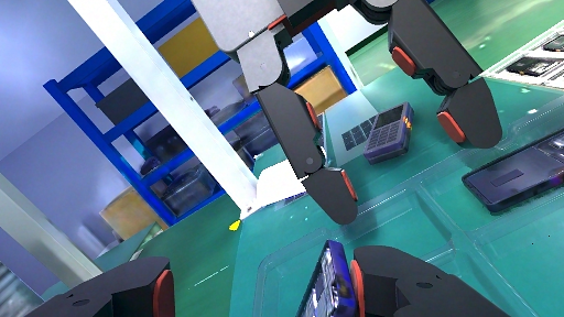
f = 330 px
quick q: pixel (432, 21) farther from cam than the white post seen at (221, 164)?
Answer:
No.
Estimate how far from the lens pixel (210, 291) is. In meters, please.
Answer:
Roughly 0.421 m from the viewpoint.
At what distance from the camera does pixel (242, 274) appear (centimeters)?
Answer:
Approximately 39.5 cm.
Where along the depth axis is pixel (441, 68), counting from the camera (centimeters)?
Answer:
About 27.0 cm from the camera.
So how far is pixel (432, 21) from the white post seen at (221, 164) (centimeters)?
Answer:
Around 36.6 cm.
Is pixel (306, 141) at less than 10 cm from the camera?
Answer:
No.
